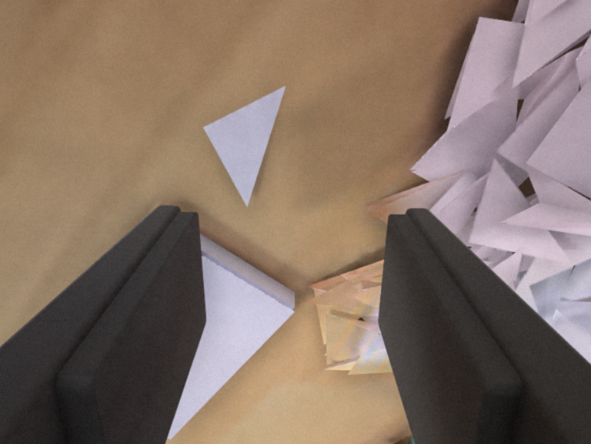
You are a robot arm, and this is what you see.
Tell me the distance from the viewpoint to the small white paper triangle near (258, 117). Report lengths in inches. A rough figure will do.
About 4 in.

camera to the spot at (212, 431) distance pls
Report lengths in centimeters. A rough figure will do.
About 14 cm.

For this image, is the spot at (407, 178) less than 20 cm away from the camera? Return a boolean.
True

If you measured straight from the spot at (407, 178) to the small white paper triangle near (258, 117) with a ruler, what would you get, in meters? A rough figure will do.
About 0.04 m.

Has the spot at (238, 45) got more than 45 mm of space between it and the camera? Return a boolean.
True

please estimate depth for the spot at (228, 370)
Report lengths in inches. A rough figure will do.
About 5 in.

